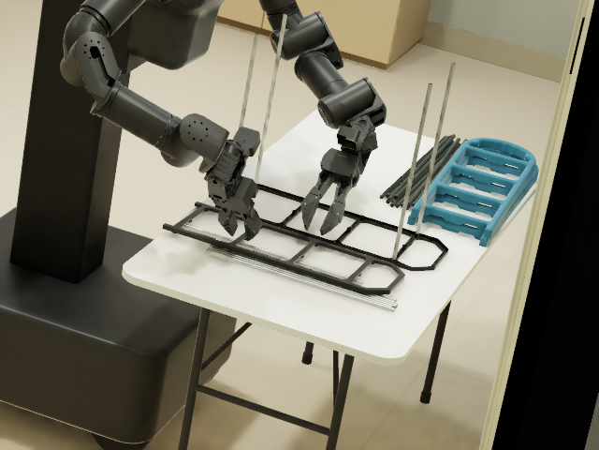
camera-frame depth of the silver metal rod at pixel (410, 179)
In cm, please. 425 centimeters.
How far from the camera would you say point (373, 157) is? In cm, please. 488 centimeters.
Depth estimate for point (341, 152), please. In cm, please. 436 centimeters.
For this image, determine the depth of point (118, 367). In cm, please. 443 centimeters.
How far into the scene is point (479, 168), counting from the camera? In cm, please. 494 centimeters.
